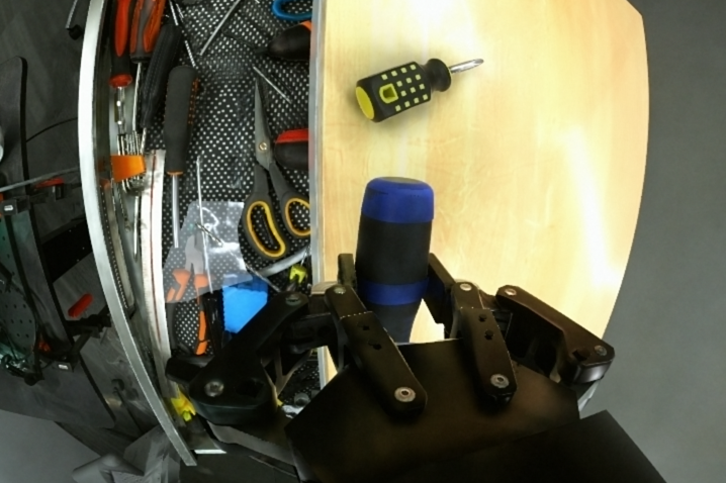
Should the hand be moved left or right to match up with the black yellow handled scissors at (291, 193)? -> left
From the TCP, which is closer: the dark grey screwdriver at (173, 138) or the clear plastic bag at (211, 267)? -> the clear plastic bag
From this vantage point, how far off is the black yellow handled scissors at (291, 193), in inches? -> about 11.8 in
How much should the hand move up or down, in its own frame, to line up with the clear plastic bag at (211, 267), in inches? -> down: 1.9 in
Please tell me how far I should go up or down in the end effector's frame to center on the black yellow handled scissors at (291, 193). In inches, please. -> up: 0.5 in
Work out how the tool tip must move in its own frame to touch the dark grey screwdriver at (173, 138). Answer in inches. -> left: 6.8 in, up: 3.1 in, forward: 4.6 in
